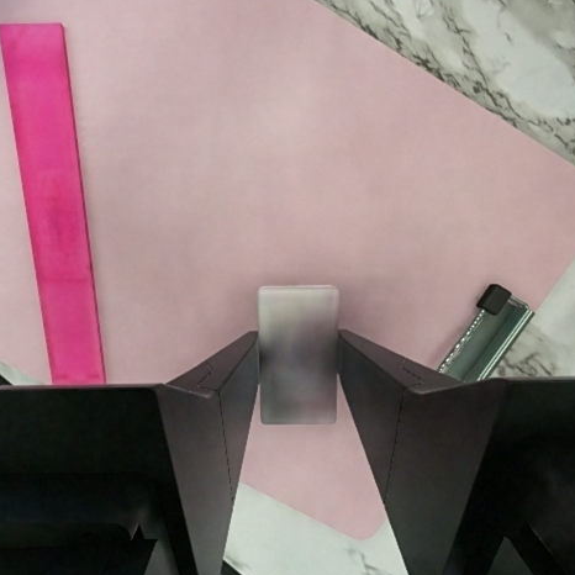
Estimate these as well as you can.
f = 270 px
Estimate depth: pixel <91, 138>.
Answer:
132 mm
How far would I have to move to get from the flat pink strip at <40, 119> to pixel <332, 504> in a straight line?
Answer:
244 mm
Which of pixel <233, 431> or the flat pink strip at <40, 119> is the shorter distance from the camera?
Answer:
Pixel <233, 431>
